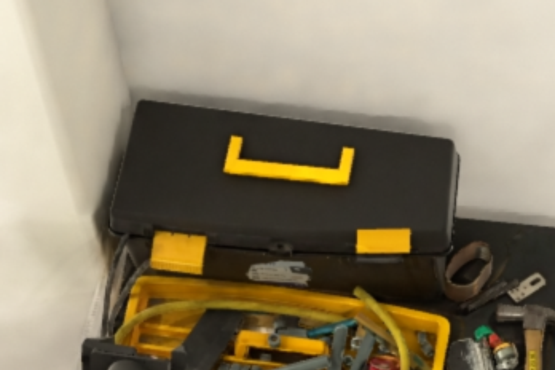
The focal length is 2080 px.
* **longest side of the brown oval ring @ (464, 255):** 0.1 m
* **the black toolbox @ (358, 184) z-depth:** 3.1 m
